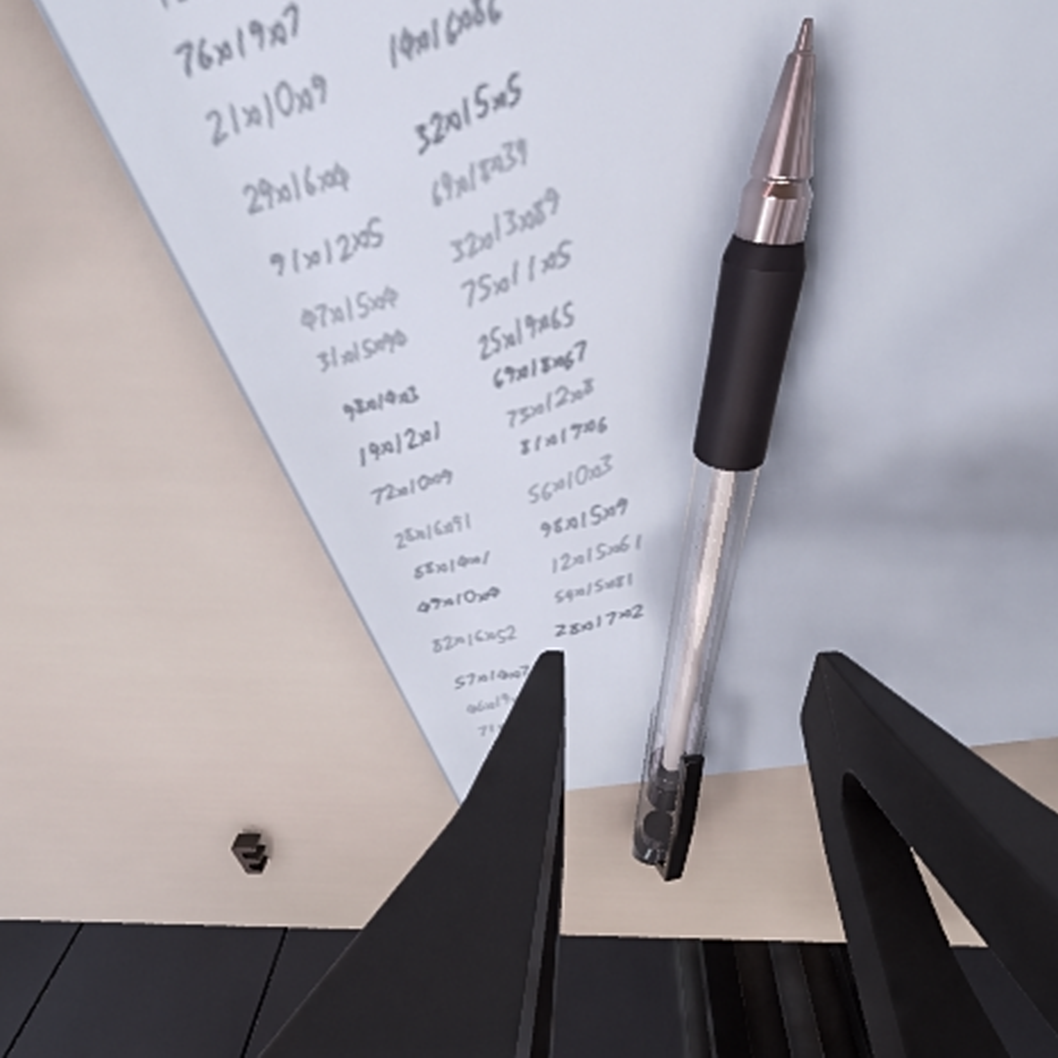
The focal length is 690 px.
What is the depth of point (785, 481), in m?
0.111
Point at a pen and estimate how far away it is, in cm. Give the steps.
Location: (746, 340)
Edge pixels: (693, 440), (765, 455)
Size in the image = sqrt((765 - 693)^2 + (455 - 440)^2) = 74 px
True size ≈ 1.0 cm
Depth = focal length * true size / size in the image = 690 * 1.0 / 74 = 9.3 cm
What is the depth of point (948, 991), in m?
0.072
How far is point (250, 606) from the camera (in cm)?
13.1
